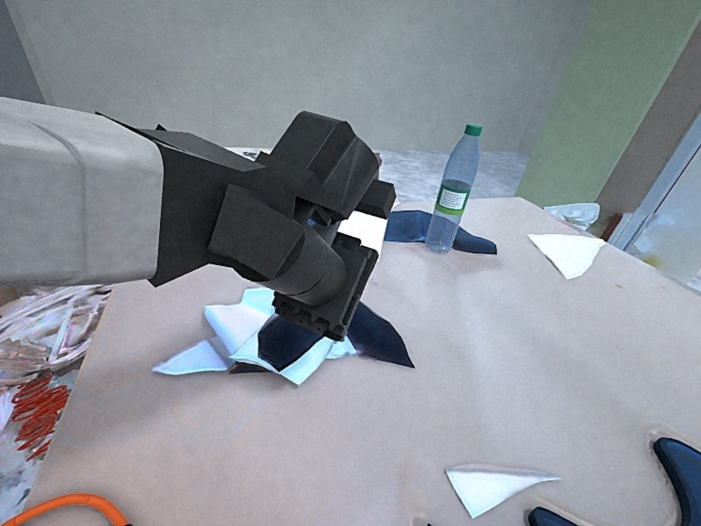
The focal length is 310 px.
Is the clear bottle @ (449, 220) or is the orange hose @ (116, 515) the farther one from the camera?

The clear bottle

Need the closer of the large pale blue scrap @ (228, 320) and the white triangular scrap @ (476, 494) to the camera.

The white triangular scrap

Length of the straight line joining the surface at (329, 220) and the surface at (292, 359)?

About 26.7cm

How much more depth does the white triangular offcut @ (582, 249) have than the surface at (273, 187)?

About 68.9cm

